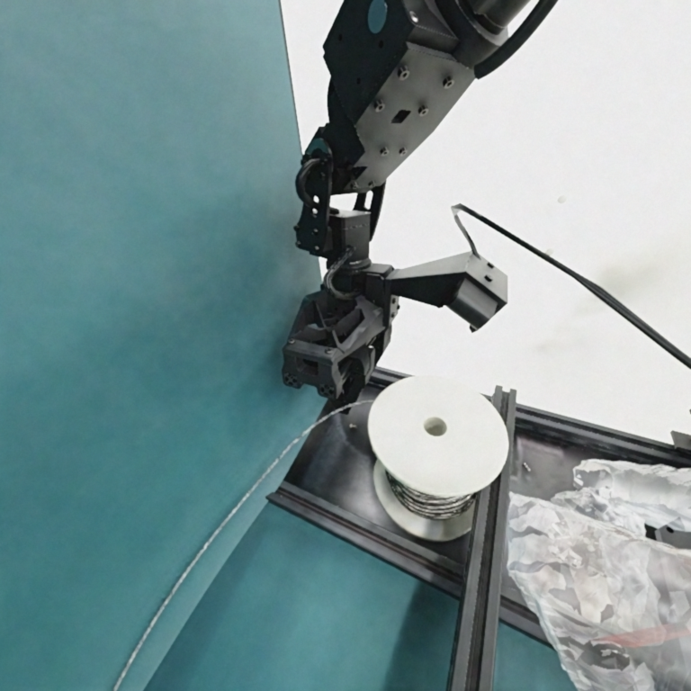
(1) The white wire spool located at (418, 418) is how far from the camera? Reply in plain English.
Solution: 24.2 centimetres.
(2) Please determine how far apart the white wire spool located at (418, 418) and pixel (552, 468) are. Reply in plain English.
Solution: Best guess: 15.5 centimetres.
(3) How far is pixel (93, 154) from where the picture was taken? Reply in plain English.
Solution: About 13.9 centimetres.
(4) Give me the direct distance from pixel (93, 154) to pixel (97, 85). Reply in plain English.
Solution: Roughly 2.8 centimetres in a straight line.
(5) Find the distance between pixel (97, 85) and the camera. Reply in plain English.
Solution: Pixel (97, 85) sits about 13.5 centimetres away.
